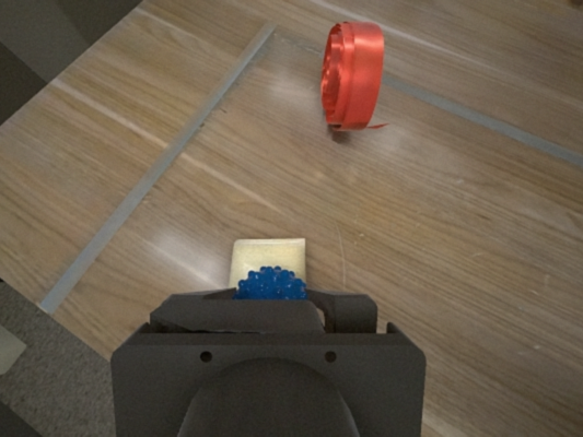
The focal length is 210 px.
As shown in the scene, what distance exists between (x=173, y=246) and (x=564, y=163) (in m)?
0.49

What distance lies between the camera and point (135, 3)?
115.5 centimetres

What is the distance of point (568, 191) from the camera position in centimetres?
29.3

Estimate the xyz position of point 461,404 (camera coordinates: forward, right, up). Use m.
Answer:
(0.212, 0.153, -0.173)

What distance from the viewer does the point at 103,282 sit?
19.8cm

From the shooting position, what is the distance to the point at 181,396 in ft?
0.21

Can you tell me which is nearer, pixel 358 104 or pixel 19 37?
pixel 358 104

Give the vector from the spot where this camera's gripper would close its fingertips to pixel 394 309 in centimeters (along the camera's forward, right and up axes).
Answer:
(5.9, 12.3, -3.1)

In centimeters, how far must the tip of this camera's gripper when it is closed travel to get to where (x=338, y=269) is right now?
9.3

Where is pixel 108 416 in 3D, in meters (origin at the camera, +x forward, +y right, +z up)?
(0.810, -0.798, -0.859)

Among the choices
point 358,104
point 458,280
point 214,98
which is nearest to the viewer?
point 358,104

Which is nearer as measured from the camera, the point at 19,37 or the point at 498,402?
the point at 498,402

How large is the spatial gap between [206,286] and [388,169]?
10.06 inches

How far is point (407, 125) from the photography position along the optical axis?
0.30m

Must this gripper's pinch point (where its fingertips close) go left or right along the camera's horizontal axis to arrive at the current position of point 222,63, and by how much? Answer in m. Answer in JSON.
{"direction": "left", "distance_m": 0.084}

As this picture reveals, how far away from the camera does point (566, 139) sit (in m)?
0.32

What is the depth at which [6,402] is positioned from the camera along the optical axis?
768 millimetres

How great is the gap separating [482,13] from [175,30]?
490 mm

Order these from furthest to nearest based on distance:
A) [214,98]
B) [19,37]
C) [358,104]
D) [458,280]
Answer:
[19,37] → [214,98] → [458,280] → [358,104]

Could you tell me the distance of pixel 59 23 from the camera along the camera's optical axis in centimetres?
89.8

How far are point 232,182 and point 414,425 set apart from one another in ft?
0.77

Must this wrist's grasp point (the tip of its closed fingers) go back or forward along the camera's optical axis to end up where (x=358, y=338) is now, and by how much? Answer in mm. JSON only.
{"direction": "back", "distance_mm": 97}

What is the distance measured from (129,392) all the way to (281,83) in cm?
34.1

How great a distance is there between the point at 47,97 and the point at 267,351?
428 mm

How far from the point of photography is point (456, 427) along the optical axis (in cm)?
20.7

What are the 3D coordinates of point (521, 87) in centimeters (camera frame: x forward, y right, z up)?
(33.5, 31.8, 18.5)

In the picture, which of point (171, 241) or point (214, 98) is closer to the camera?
point (171, 241)
